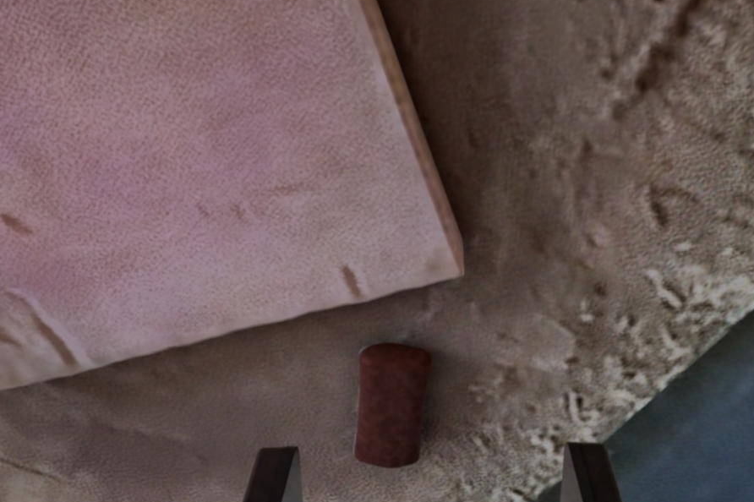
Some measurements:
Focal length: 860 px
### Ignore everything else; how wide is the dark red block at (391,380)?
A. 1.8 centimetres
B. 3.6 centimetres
A

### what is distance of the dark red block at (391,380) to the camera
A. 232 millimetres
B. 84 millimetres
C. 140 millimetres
A

